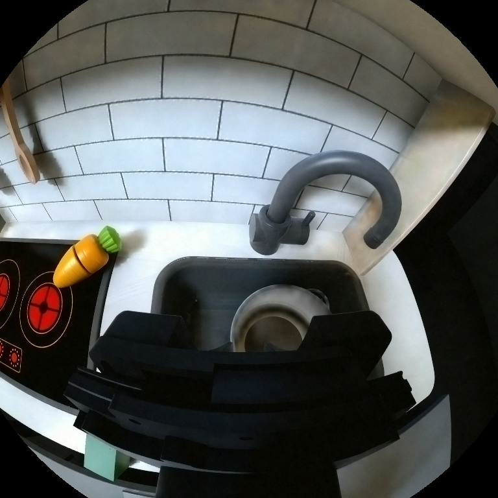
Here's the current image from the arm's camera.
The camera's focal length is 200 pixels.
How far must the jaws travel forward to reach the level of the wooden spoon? 2.9 cm
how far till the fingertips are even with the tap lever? 10.2 cm
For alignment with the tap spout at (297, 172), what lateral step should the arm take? Right 3.9 cm
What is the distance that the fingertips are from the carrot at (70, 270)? 17.9 cm
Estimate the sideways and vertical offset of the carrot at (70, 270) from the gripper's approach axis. Left 17.0 cm; up 5.3 cm
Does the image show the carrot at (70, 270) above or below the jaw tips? Above
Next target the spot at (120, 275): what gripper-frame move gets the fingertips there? Left 13.5 cm; up 2.8 cm; forward 5.4 cm
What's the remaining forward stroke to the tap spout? 5.9 cm
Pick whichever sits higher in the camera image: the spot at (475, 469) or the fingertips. The fingertips
